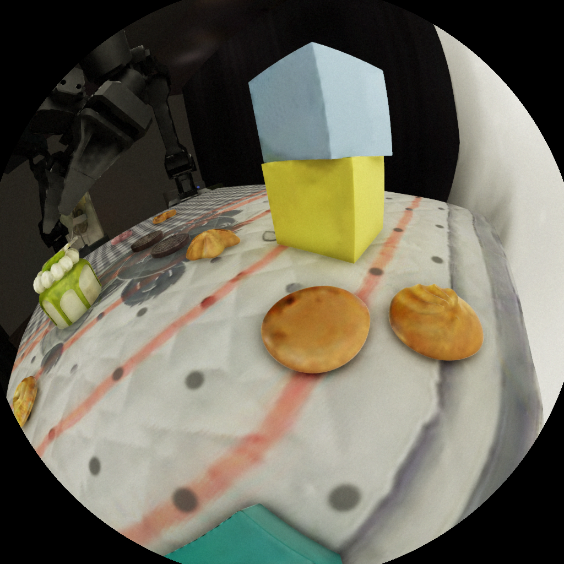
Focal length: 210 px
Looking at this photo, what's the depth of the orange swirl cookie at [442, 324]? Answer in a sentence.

The depth is 56 mm.

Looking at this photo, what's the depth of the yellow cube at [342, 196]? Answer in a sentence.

The depth is 93 mm.

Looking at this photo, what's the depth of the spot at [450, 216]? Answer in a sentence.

The depth is 154 mm.

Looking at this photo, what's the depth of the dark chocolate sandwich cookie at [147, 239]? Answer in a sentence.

The depth is 207 mm.

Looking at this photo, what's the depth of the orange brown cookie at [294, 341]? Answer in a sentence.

The depth is 70 mm.

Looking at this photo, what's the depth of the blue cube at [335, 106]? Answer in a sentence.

The depth is 65 mm.

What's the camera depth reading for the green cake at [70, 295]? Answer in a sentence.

It's roughly 103 mm from the lens.

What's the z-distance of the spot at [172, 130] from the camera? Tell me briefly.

Roughly 391 mm from the viewpoint.

